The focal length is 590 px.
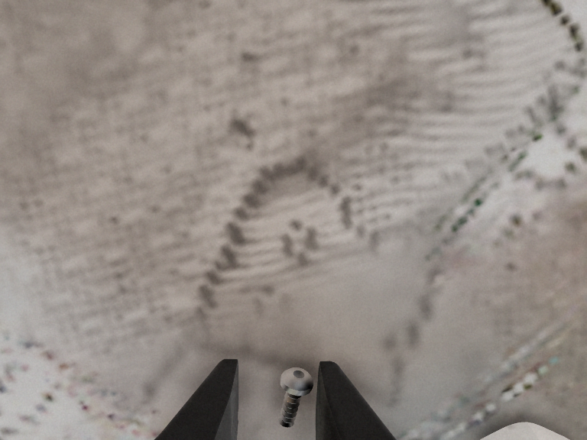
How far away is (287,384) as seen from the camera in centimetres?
10.8

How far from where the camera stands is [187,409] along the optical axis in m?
0.09

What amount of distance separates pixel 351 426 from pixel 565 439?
0.200 ft

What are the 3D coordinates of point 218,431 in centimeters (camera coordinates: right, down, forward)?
(-1.0, 2.8, 8.0)

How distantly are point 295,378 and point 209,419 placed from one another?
0.03 meters

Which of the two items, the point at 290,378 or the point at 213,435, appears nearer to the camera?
the point at 213,435

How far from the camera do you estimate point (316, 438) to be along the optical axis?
11.0cm

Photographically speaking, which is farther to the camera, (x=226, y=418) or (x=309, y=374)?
(x=309, y=374)

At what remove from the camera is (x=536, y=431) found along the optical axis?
115 mm

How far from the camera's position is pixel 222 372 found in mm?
101

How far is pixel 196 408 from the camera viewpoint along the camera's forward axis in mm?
86

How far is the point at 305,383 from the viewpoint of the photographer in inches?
4.27

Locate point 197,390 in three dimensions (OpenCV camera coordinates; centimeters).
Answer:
(-1.5, 2.7, 9.3)

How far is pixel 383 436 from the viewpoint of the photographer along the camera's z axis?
7.8 cm

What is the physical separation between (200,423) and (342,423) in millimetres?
19

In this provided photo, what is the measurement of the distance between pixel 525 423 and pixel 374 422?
0.05 m
